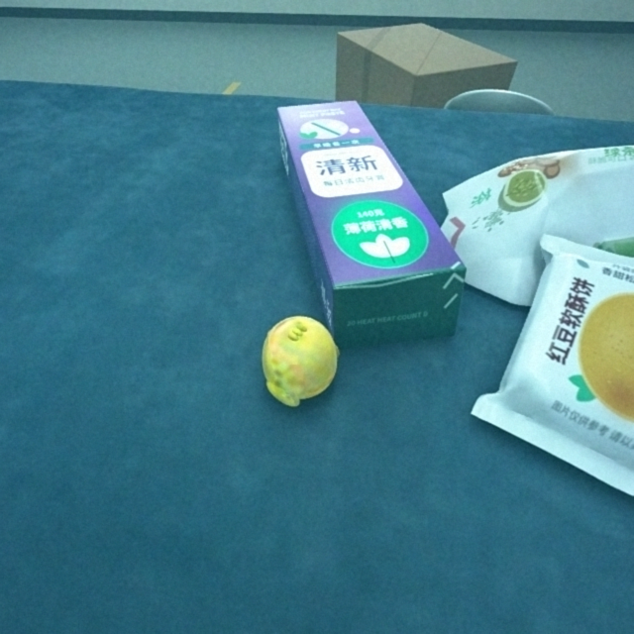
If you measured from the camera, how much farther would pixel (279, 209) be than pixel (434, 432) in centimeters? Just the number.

9.5

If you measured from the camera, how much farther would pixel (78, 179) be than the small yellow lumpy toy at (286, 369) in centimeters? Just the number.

13.0

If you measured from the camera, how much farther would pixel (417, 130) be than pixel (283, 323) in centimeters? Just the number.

16.8

